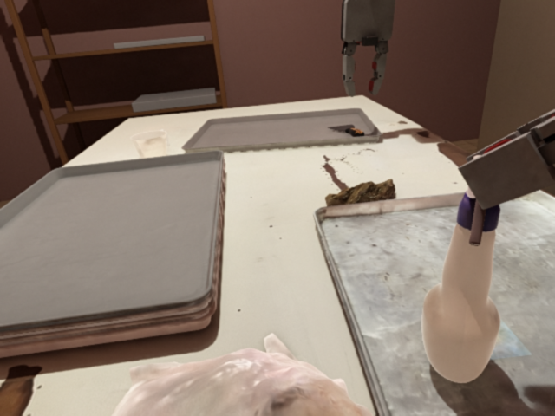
As for the beige long-necked container located at (468, 305) and the grey tray located at (278, 137), the farther away is the grey tray.
In the real scene, the grey tray located at (278, 137) and the beige long-necked container located at (468, 305) are separated by 1.060m, point to point.
A string stretched from point (309, 129) to point (512, 164) would measure 1.190m.
The depth gap between point (433, 386) and the farther point (506, 317) is 0.077m.
In this image, the depth of point (35, 285) is roughly 0.549m.
